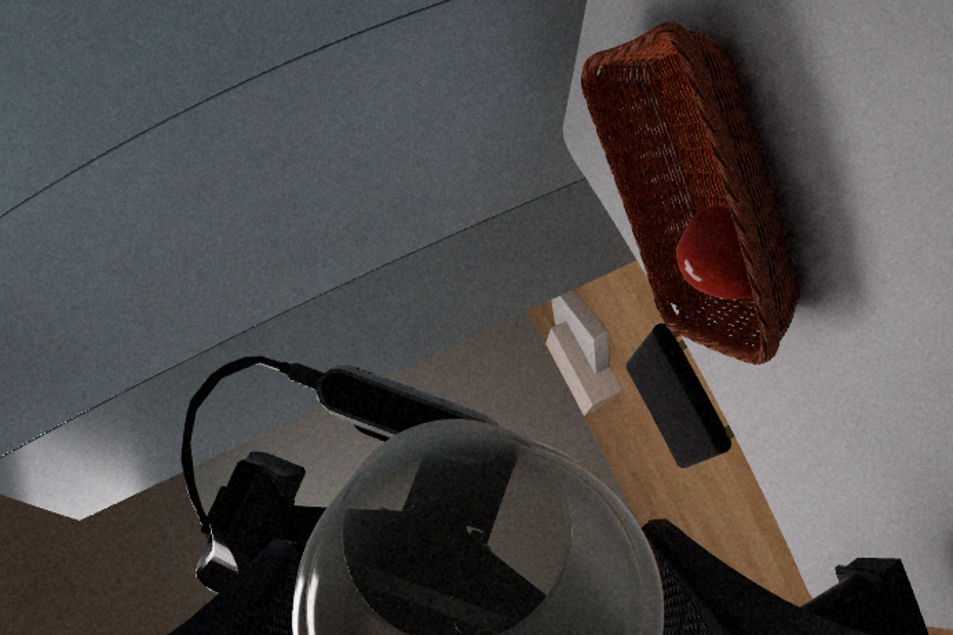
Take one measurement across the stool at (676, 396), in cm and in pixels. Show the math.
Physical size ≈ 36.6 cm
Edge pixels: (645, 338), (710, 458)
Size in the image = √((710 - 645)² + (458 - 338)²) = 136 px
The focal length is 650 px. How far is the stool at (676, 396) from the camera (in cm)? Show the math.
Distance = focal length · physical size / size in the image = 650 · 36.6 / 136 = 174.9 cm
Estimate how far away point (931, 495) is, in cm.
41.6
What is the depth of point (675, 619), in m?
0.096
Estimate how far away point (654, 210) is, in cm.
61.9
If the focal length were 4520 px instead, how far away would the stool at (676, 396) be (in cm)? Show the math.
Distance = focal length · physical size / size in the image = 4520 · 36.6 / 136 = 1216.4 cm
